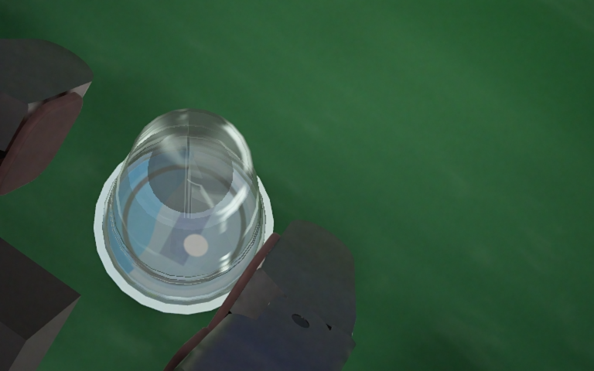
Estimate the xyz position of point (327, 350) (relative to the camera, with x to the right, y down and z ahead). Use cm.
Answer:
(0.7, 3.9, 34.4)

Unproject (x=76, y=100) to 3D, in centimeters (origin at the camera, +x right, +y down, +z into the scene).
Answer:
(-6.0, -2.3, 39.2)

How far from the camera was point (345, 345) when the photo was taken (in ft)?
1.15

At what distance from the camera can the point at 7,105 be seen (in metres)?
0.37

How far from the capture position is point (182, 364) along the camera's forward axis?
307mm

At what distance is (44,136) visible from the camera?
38.8 centimetres

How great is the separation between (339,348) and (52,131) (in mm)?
103

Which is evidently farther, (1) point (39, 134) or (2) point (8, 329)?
(1) point (39, 134)

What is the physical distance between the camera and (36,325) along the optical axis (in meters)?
0.24

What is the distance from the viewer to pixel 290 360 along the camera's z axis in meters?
0.33

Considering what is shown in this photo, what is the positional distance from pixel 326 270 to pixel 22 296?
0.15 metres

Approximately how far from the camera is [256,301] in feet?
1.20

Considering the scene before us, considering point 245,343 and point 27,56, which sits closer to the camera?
point 245,343

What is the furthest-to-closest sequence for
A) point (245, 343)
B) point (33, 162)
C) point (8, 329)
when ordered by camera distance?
point (33, 162), point (245, 343), point (8, 329)

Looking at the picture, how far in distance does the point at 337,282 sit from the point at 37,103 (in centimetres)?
9.1

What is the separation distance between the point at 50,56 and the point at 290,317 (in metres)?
0.11

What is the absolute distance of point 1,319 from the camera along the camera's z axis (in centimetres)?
23.5
